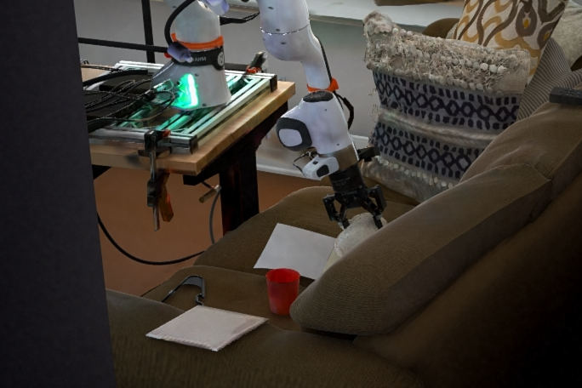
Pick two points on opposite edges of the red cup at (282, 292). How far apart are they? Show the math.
True span: about 10.6 cm
Edge pixels: (282, 268), (282, 314)
Apparent span = 314 - 268 = 46 px
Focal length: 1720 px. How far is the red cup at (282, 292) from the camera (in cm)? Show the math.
Depth = focal length * true span / apparent span = 1720 * 10.6 / 46 = 396.3 cm
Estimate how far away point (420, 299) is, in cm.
314.0
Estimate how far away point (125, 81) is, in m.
4.453
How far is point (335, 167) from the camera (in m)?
3.896
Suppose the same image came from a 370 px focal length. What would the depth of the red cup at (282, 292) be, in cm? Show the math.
Depth = focal length * true span / apparent span = 370 * 10.6 / 46 = 85.3 cm
